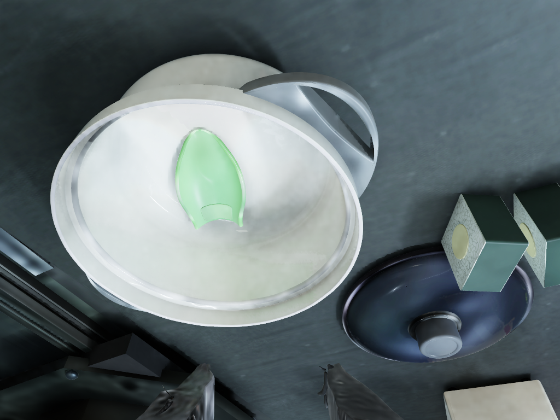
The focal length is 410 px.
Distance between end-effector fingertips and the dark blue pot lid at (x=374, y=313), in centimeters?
16.2
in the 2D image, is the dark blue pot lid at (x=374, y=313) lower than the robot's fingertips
no
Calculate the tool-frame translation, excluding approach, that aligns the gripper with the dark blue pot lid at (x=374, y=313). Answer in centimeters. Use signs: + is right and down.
(6.4, 7.9)
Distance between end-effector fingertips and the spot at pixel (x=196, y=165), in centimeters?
11.9
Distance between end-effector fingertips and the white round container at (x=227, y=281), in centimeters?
9.8
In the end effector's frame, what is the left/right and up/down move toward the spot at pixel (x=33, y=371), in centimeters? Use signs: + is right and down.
(-17.1, 13.4)
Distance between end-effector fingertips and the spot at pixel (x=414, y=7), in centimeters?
14.4
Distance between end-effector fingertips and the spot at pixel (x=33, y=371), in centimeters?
25.4
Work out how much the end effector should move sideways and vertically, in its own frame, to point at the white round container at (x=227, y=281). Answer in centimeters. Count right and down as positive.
(-2.3, 3.1)
